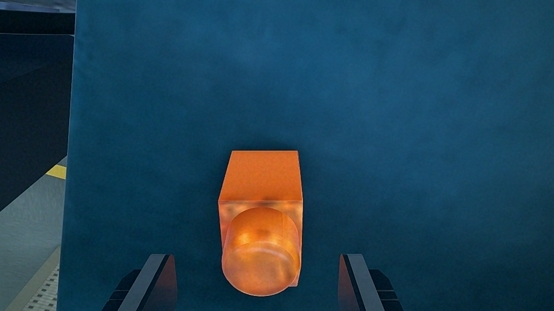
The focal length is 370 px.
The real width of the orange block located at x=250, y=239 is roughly 3 cm.
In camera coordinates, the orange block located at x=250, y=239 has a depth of 11 cm.
